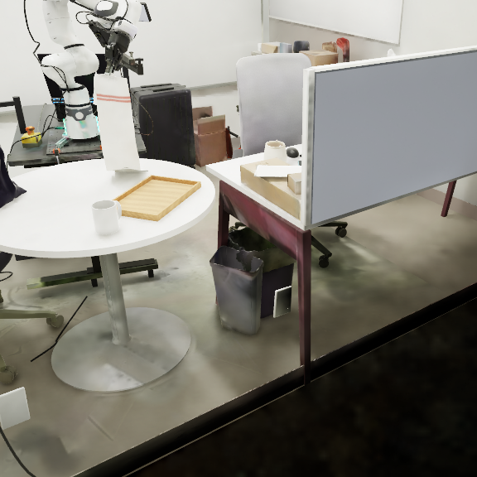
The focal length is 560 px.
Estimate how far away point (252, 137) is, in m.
3.203
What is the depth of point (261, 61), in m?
3.140
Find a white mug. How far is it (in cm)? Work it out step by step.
Pixel: (100, 209)
Opposite edges: (106, 199), (106, 234)
Size in pixels = 234 - 199 = 35 px
Actual size ≈ 12.5 cm
Distance from the camera = focal length * actual size / size in pixels = 560 * 12.5 / 35 = 200.0 cm
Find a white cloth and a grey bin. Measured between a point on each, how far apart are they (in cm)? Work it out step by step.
White cloth: pixel (124, 157), depth ≈ 233.0 cm
Grey bin: pixel (231, 278), depth ≈ 251.4 cm
Difference across the image ≈ 65.9 cm
Depth difference = 251.4 - 233.0 = 18.4 cm
Distance = sqrt(difference across the image^2 + depth difference^2) = sqrt(65.9^2 + 18.4^2) = 68.4 cm
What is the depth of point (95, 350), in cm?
248.8
